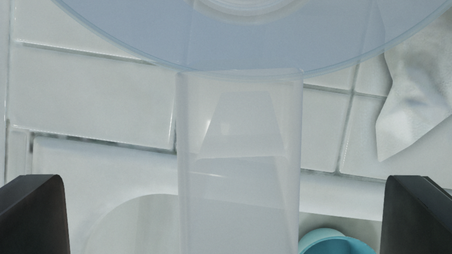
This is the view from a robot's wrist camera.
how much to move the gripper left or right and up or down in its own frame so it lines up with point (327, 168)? Right 58mm, down 57mm
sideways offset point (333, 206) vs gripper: Right 63mm
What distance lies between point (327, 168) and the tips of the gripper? 228mm
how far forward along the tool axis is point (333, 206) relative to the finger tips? 212mm
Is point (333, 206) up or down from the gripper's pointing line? Down
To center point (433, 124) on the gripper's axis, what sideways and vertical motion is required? Right 122mm, down 23mm
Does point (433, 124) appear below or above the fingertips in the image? Above
